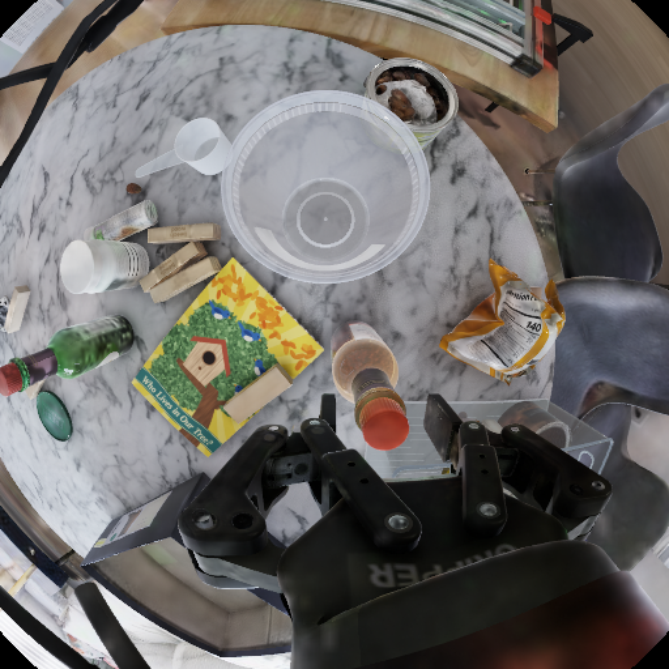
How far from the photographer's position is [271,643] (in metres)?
0.321

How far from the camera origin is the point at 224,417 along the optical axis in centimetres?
31.7

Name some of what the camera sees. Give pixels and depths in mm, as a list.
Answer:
- orange snack bag (497,331): 271 mm
- chair (587,234): 572 mm
- wooden block (9,326): 268 mm
- translucent large tub (358,177): 249 mm
- measuring cup (195,141): 251 mm
- yellow picture book (220,349): 302 mm

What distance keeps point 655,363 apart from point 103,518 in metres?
1.157

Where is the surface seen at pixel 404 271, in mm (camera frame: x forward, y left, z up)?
(300, -70, 64)

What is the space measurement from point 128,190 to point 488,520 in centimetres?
39.4

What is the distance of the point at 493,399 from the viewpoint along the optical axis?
33.3cm

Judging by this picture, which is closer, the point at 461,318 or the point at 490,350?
the point at 490,350

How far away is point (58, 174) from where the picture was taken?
0.255 meters

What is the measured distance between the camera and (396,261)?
0.298 meters

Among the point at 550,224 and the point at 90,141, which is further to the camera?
the point at 550,224

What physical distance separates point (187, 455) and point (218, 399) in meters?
0.104

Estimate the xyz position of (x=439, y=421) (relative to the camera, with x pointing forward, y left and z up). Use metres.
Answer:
(0.141, -0.051, -0.042)

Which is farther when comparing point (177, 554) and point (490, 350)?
point (177, 554)

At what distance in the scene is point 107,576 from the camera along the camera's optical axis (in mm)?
282

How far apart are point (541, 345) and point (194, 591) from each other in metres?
0.682

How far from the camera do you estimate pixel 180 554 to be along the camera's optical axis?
0.377 metres

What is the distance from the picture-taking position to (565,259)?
0.561m
